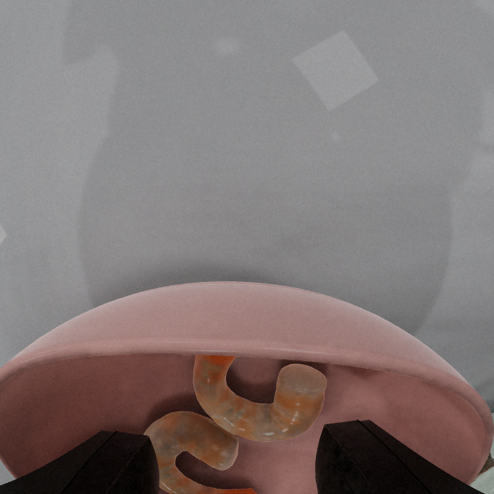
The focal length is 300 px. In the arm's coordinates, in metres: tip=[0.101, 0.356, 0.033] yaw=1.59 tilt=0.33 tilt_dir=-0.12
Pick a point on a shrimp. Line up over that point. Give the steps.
Shrimp: at (181, 429)
Spot straight below the gripper: (241, 384)
Offset right in the picture ~ -0.021 m
Offset up in the picture ~ -0.014 m
Picture right, in the arm's axes = (cos(yaw), sin(yaw)) = (cos(1.59), sin(1.59)) = (-0.019, 1.000)
Picture up, in the arm's axes = (-sin(yaw), cos(yaw)) = (-1.000, -0.019)
Move = offset right * picture right + offset up * picture up = -0.021 * (-0.019, 1.000) + (-0.014) * (-1.000, -0.019) = (0.014, -0.021) m
Goal = tip + move = (0.101, 0.356) + (0.014, -0.021) = (0.115, 0.335) m
Length of the move = sqrt(0.014**2 + (-0.021)**2) = 0.025 m
Lined up before the move (within 0.02 m)? 0.025 >= 0.02, so no
